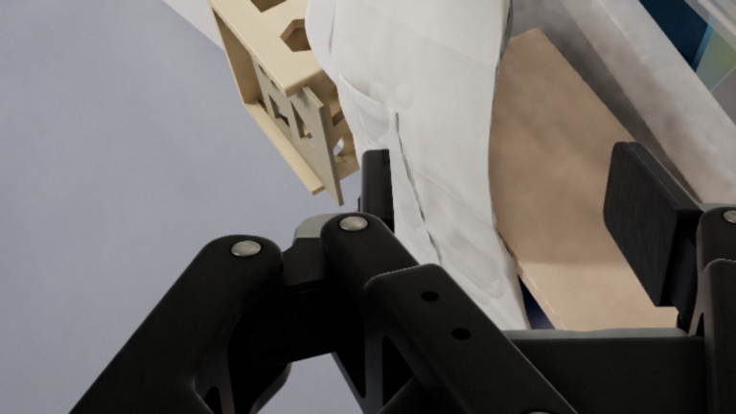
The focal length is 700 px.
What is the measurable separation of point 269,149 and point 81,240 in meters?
0.298

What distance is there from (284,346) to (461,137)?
0.110m

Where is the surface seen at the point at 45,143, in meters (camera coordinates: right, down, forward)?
(-0.594, -0.117, 1.297)

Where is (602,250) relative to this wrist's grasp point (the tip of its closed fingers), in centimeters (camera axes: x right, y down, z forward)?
(4.3, 2.1, 5.1)

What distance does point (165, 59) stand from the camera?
1.449 m

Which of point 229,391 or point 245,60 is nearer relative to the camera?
point 229,391

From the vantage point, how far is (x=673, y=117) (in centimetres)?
22.2

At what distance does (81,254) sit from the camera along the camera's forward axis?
0.982 metres

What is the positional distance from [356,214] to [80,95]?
1441 mm

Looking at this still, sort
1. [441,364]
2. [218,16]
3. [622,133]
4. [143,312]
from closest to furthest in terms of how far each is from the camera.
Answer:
[441,364] < [622,133] < [218,16] < [143,312]

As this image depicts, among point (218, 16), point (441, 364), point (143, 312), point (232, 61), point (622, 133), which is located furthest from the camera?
point (143, 312)

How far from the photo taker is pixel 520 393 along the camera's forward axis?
80mm

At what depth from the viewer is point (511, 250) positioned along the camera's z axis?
22.3 centimetres

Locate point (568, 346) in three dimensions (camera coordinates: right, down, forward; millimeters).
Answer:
(28, 19, 97)

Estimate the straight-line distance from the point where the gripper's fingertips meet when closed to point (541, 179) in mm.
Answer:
68

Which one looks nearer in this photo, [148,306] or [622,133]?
[622,133]

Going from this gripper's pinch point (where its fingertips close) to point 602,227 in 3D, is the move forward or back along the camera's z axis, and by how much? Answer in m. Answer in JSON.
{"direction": "forward", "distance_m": 0.054}

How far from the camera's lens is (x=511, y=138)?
243 millimetres

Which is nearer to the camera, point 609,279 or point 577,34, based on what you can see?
point 609,279

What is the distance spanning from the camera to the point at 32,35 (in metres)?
1.826

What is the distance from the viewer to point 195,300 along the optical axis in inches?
4.15

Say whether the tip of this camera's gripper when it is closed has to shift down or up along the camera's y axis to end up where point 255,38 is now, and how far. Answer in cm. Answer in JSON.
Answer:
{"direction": "up", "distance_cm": 12.3}

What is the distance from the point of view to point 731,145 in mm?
215

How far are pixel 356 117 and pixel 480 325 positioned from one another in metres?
0.212

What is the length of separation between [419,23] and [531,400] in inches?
6.68

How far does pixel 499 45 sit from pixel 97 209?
3.225ft

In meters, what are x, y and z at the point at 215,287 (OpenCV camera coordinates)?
(-0.023, 0.012, 0.108)
